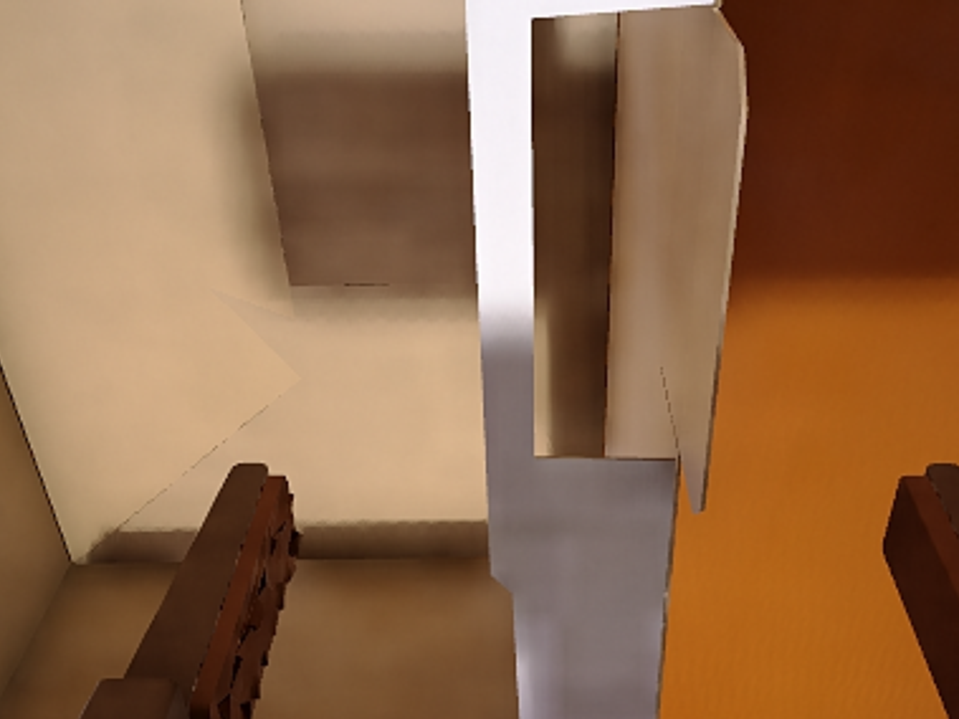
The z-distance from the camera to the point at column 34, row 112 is 206 mm.
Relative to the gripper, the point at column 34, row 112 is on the left.
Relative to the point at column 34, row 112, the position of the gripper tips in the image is lower.
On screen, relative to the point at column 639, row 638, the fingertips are higher.
